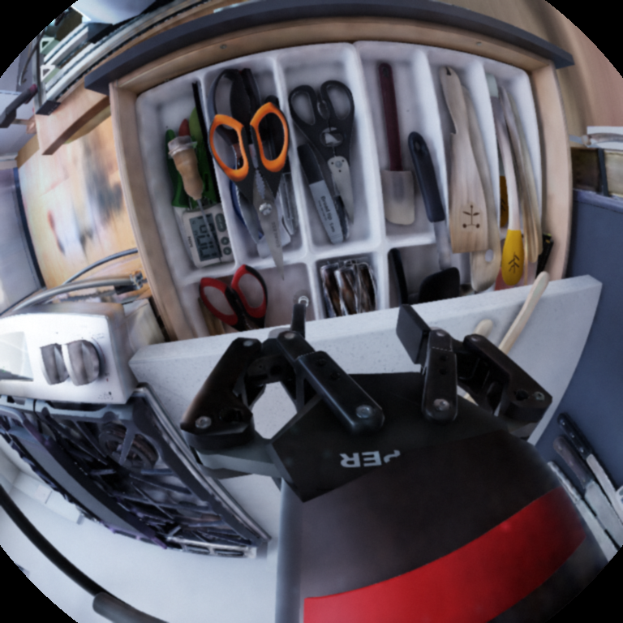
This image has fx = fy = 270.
Input: In a straight line, how far is the range knob seen at [81, 356] from the fingertips? Reply in plain English.
Output: Distance from the fingertips to the range knob seen at [81, 356]: 29.9 centimetres.
Input: In a straight line, how far is the black-handled scissors seen at [334, 124] from the fingertips? Reply in plain English.
Output: Distance from the fingertips to the black-handled scissors seen at [334, 124]: 25.8 centimetres.
Input: In a straight line, how far is pixel [480, 62] from the fingertips? Tell me briefly.
Output: Distance from the fingertips to pixel [480, 62]: 40.6 centimetres.
Input: In a straight line, how far is the light wooden utensil seen at [504, 345] from the fingertips? Reply in plain English.
Output: Distance from the fingertips to the light wooden utensil seen at [504, 345]: 21.8 centimetres.
Input: In a straight line, how far is pixel [322, 79] from the fingertips? Tell me briefly.
Output: Distance from the fingertips to pixel [322, 79]: 31.8 centimetres.
Input: In a straight line, how far is pixel [156, 437] from the fingertips? Tell me briefly.
Output: Distance from the fingertips to pixel [156, 437]: 29.1 centimetres.
